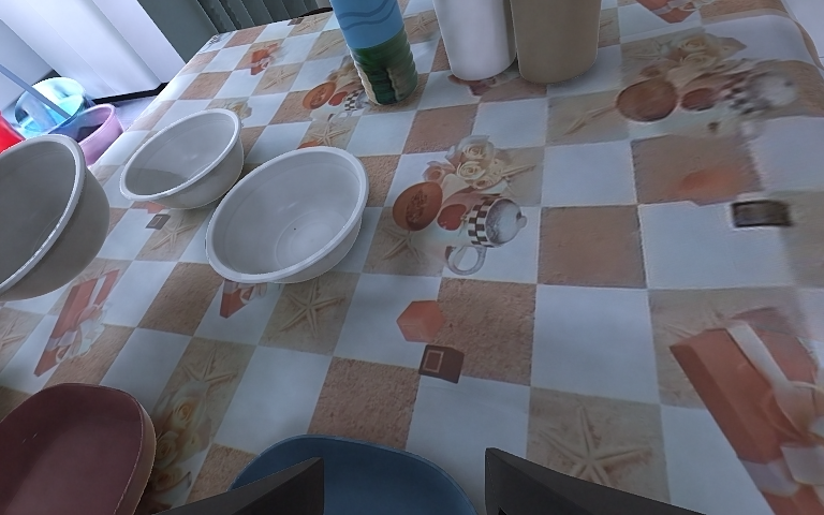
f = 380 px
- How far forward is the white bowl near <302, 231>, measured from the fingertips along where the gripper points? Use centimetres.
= 24
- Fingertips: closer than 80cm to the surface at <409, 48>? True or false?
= True
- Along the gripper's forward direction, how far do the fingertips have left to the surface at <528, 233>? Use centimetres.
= 18
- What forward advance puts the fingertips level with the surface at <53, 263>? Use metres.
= 0.15
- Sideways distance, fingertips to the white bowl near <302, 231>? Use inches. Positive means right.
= -4
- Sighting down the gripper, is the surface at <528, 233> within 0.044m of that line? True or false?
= False
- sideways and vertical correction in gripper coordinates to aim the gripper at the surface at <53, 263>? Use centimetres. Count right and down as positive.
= -23, -5
